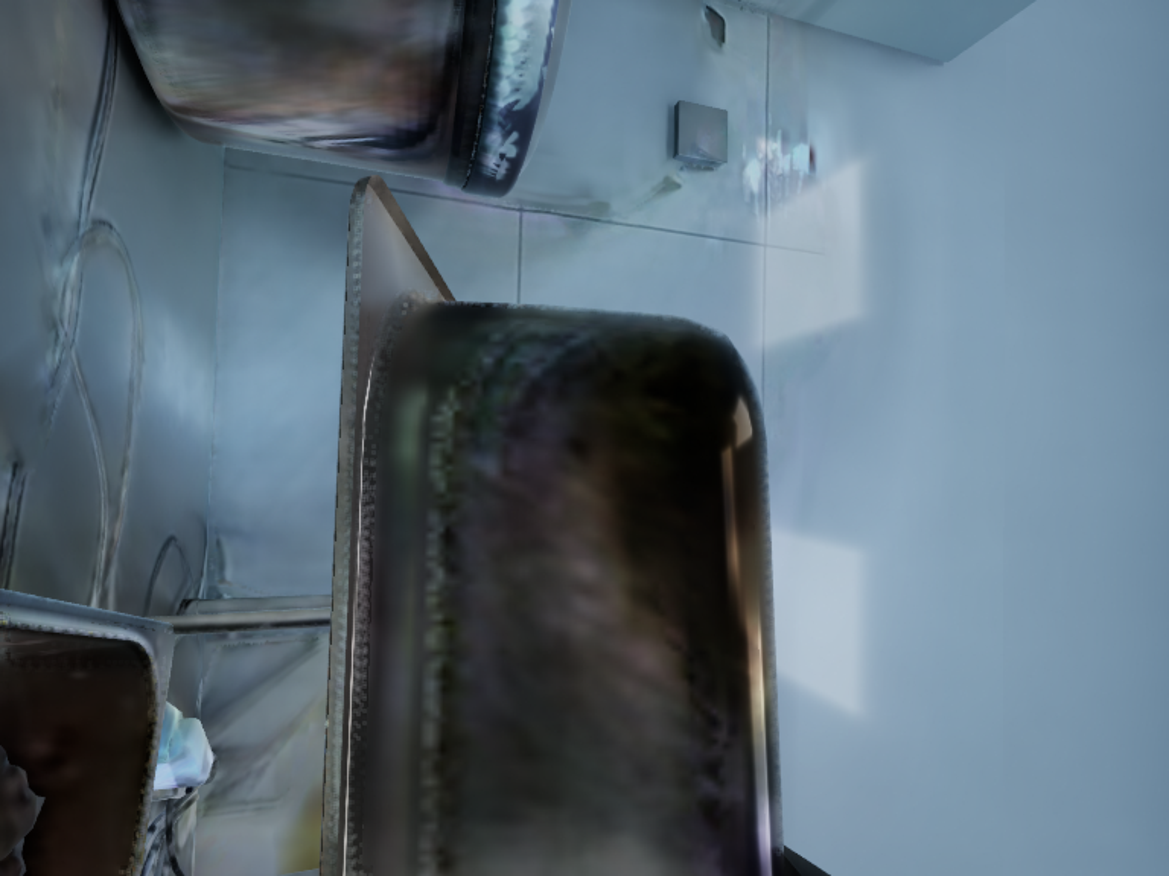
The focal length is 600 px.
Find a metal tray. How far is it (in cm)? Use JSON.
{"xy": [527, 634], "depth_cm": 12.8}
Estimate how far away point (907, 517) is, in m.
1.056
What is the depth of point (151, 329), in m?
0.542
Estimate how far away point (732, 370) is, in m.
0.148
